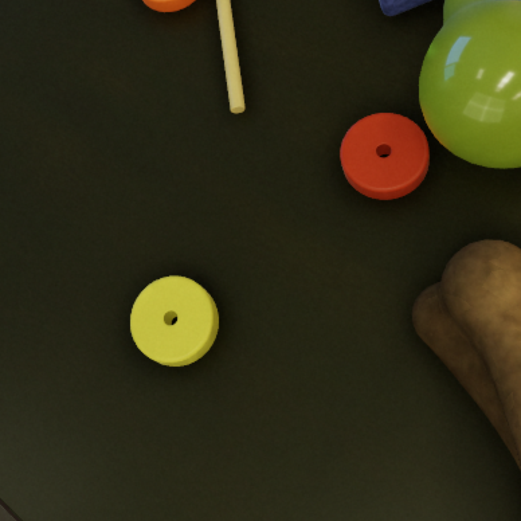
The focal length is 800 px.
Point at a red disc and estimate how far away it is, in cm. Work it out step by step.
Position in the image: (367, 176)
Edge pixels: (340, 156), (429, 156)
Size in the image = 429 - 340 = 89 px
Actual size ~ 3.4 cm
Distance from the camera = focal length * actual size / size in the image = 800 * 3.4 / 89 = 30.6 cm
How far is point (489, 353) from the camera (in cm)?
25.8
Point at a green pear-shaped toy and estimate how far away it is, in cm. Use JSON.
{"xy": [516, 57], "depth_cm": 26.0}
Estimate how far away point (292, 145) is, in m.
0.34
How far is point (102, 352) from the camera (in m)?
0.32
